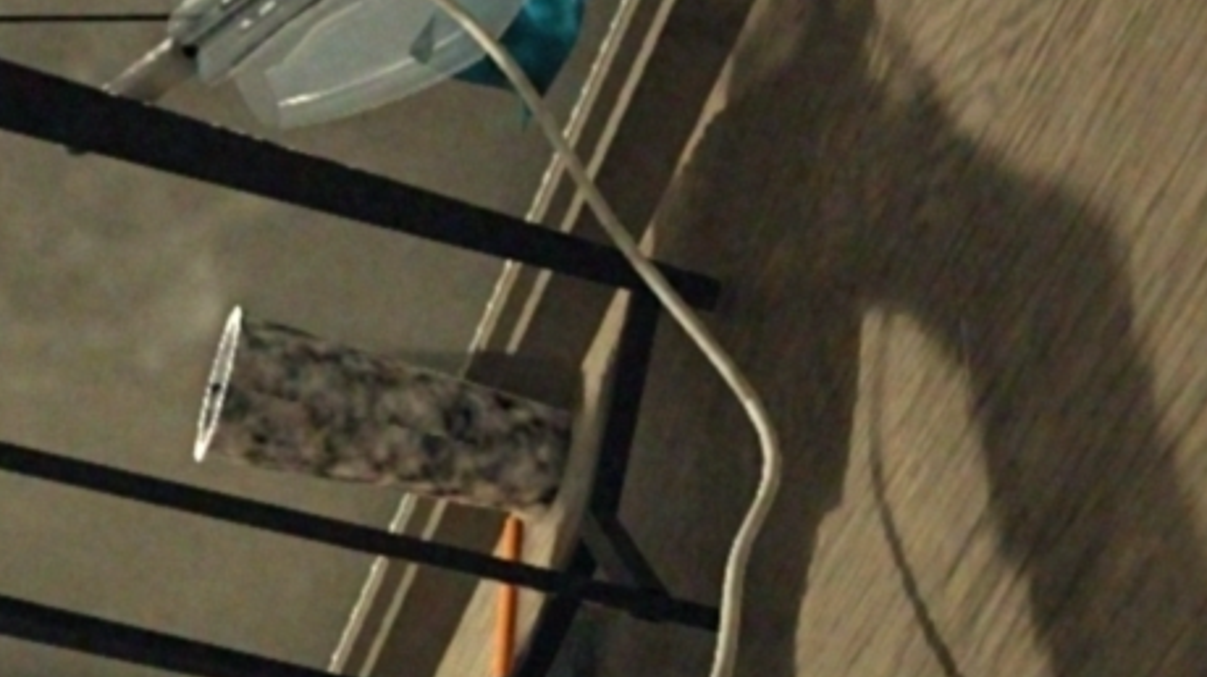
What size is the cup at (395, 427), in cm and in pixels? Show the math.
Real size: about 20.9 cm
Edges: (209, 381), (563, 469)
Size in pixels = sqrt((563 - 209)^2 + (469 - 381)^2) = 365 px
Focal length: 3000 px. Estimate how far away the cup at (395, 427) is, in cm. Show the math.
Depth = focal length * real size / size in pixels = 3000 * 20.9 / 365 = 171.8 cm
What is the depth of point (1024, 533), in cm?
100.7
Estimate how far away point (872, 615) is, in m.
1.133
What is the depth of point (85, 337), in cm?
171.6
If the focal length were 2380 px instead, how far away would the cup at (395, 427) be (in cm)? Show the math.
Depth = focal length * real size / size in pixels = 2380 * 20.9 / 365 = 136.3 cm
